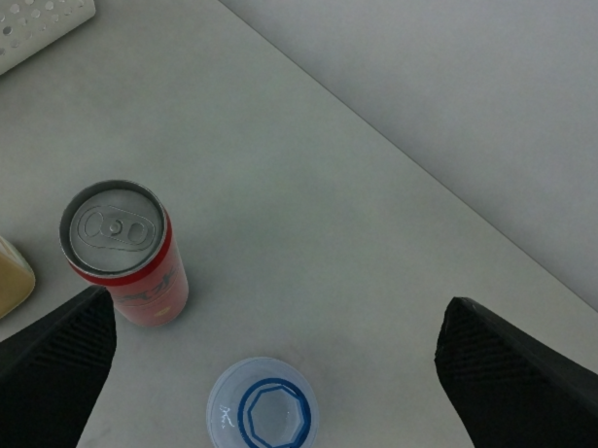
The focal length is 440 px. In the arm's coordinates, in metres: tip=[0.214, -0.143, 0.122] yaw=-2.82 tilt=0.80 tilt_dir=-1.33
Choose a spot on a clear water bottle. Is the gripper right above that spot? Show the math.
Clear water bottle: pixel (283, 401)
Spot straight below the gripper: (248, 364)
Error right in the image ≈ 0.015 m
Error up in the image ≈ -0.019 m
Image right, in the arm's axes = (cos(yaw), sin(yaw)) = (cos(-2.82), sin(-2.82)) = (-0.949, -0.316)
Image up, in the arm's axes = (-sin(yaw), cos(yaw)) = (0.316, -0.949)
Move = error right · image right + error up · image up = 0.015 · (-0.949, -0.316) + (-0.019) · (0.316, -0.949) = (-0.020, 0.013) m
Goal = tip + move = (0.214, -0.143) + (-0.020, 0.013) = (0.194, -0.130) m
Length of the move = √((-0.020)² + 0.013²) = 0.024 m
Lined up (within 0.02 m)? 0.024 ≥ 0.02, so no
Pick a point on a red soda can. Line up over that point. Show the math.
Red soda can: pixel (105, 218)
Spot straight below the gripper: (248, 364)
Error right in the image ≈ -0.079 m
Error up in the image ≈ 0.065 m
Image right, in the arm's axes = (cos(yaw), sin(yaw)) = (cos(-2.82), sin(-2.82)) = (-0.949, -0.316)
Image up, in the arm's axes = (-sin(yaw), cos(yaw)) = (0.316, -0.949)
Move = error right · image right + error up · image up = -0.079 · (-0.949, -0.316) + 0.065 · (0.316, -0.949) = (0.096, -0.037) m
Goal = tip + move = (0.214, -0.143) + (0.096, -0.037) = (0.310, -0.180) m
Length of the move = √(0.096² + (-0.037)²) = 0.103 m
Lined up to begin with (within 0.02 m)? 0.103 ≥ 0.02, so no
